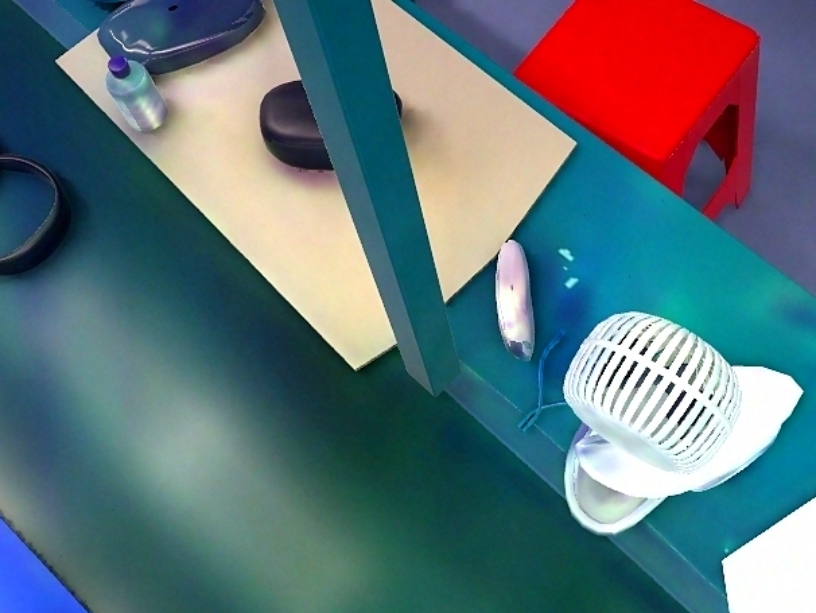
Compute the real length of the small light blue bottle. I'd say 9.3 cm.
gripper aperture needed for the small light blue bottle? Around 4.8 cm, I'd say.
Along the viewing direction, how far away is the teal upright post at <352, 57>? That's 59.7 cm.
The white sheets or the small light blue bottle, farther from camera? the small light blue bottle
